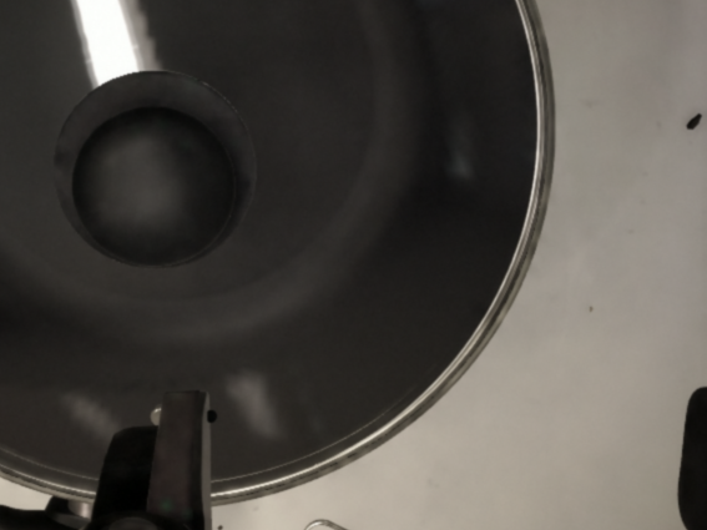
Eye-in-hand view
Operator: Which way, up or down in the wrist camera picture, should the jaws move so they point straight at the spot at pixel (677, 529)?
Robot: In the gripper's camera frame, the direction toward the spot at pixel (677, 529) is down.
Operator: Are my finger tips less than 10 cm off from the spot at pixel (562, 311)?
Robot: no
Operator: Tell me the sideways distance I'd have to cover to line up with the spot at pixel (596, 250). [centimeters] Roughly is fine.
Robot: Relative to the jaws, the side-to-side position of the spot at pixel (596, 250) is 13 cm right.
Operator: Right or left: which way to slide the gripper toward the spot at pixel (677, 529)?
Robot: Compared with the jaws, the spot at pixel (677, 529) is off to the right.
Operator: how far is the spot at pixel (596, 250) in front of gripper along the direction its pointing
[centimeters] Roughly is fine.
Robot: Depth-wise, along the approach, the spot at pixel (596, 250) lies in front of the fingers by 30 cm.
